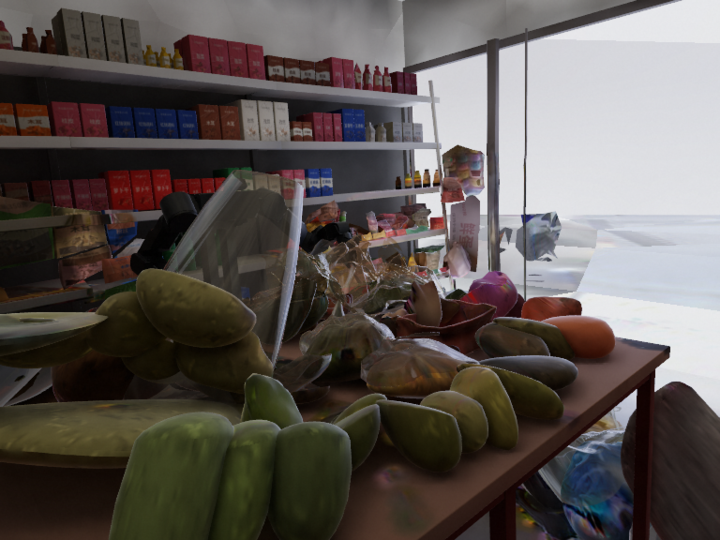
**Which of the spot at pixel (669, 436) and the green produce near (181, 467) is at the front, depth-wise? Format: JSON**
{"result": "green produce near (181, 467)"}

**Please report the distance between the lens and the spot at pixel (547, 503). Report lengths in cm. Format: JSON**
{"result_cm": 200}

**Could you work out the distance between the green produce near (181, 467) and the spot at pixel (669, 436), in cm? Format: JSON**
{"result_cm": 140}

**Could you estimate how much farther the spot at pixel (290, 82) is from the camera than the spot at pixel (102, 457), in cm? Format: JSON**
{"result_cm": 239}

